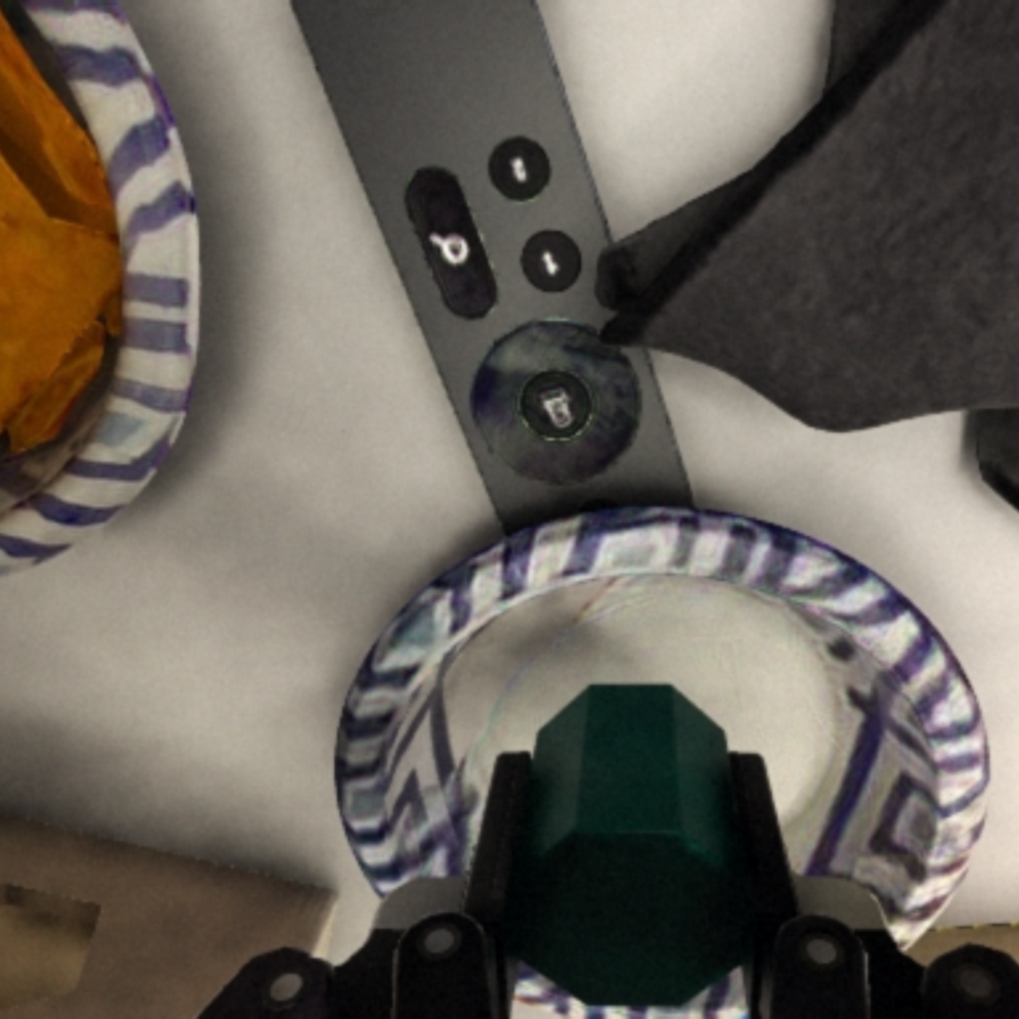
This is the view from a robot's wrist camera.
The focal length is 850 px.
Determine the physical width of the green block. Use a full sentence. The breadth of the green block is about 35 millimeters.
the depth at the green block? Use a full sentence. Seen from the camera, the green block lies at a depth of 133 millimeters.
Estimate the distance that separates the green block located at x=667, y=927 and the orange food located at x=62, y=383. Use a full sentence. The distance separating the green block located at x=667, y=927 and the orange food located at x=62, y=383 is roughly 158 millimeters.
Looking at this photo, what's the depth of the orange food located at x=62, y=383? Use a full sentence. The orange food located at x=62, y=383 sits 175 millimeters from the camera.
